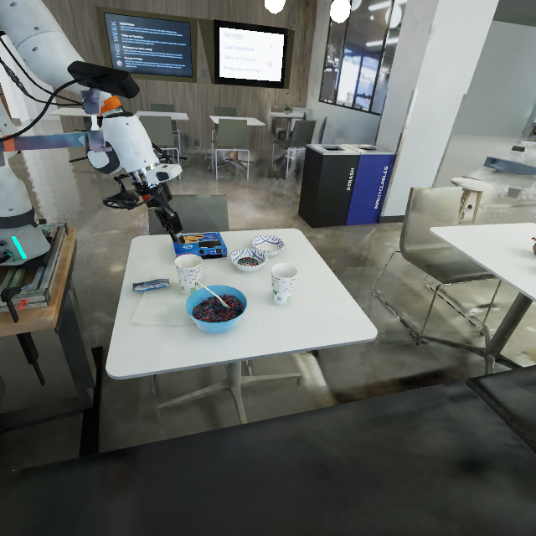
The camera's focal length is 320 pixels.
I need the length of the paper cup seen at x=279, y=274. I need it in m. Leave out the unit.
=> 0.13
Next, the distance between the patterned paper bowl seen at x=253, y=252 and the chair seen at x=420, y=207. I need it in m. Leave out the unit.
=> 1.40
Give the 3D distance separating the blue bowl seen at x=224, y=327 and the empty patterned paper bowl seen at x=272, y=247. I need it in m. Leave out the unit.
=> 0.57
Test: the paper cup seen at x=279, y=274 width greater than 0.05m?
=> yes
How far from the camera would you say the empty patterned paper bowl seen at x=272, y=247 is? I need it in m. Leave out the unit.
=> 1.37
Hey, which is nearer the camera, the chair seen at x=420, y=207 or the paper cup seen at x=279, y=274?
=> paper cup
